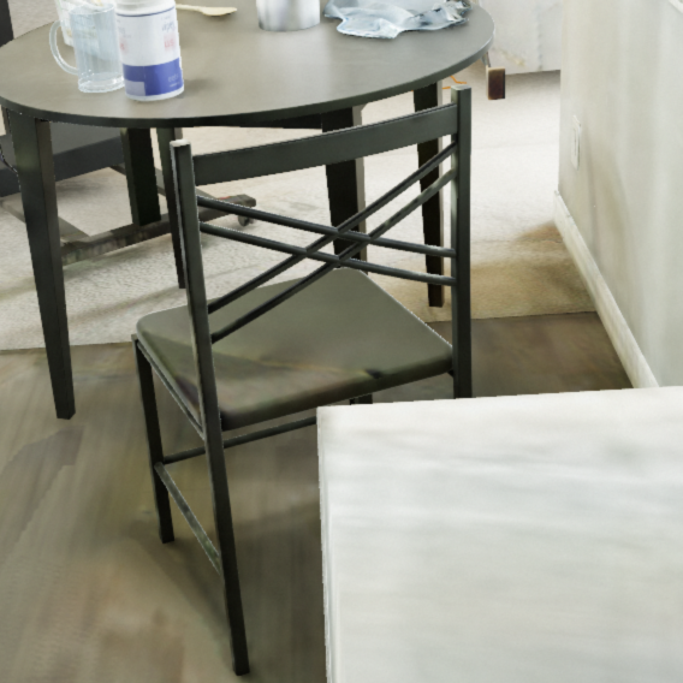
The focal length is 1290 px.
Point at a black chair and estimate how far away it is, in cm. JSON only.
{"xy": [328, 358], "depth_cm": 202.6}
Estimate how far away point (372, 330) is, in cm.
210.2
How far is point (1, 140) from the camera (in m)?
4.174
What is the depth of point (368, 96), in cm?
227.0
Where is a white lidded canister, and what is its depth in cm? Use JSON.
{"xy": [146, 42], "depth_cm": 229.5}
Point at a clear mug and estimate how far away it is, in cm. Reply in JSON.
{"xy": [91, 69], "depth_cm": 241.3}
